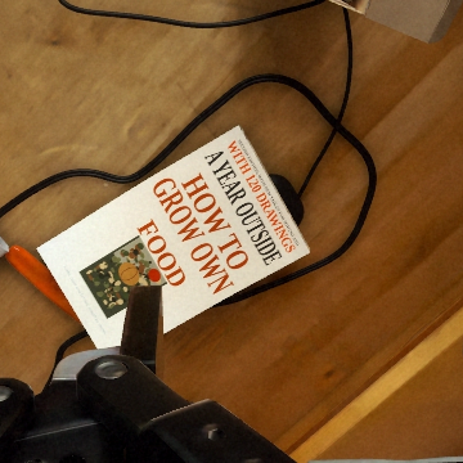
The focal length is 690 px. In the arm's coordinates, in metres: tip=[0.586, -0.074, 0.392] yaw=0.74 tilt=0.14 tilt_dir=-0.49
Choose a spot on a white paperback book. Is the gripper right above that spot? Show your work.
White paperback book: pixel (183, 232)
Going straight down, the gripper lands at: (197, 41)
Gap right in the image ≈ -0.014 m
Gap up in the image ≈ -0.131 m
Image right, in the arm's axes = (cos(yaw), sin(yaw)) = (cos(0.74), sin(0.74)) = (0.738, 0.674)
Image up, in the arm's axes = (-sin(yaw), cos(yaw)) = (-0.674, 0.738)
Move = gap right × image right + gap up × image up = -0.014 × (0.738, 0.674) + (-0.131) × (-0.674, 0.738) = (0.078, -0.106) m
Goal = tip + move = (0.586, -0.074) + (0.078, -0.106) = (0.664, -0.180) m
Distance to move = √(0.078² + (-0.106)²) = 0.132 m
Lined up (within 0.02 m)? 0.132 ≥ 0.02, so no
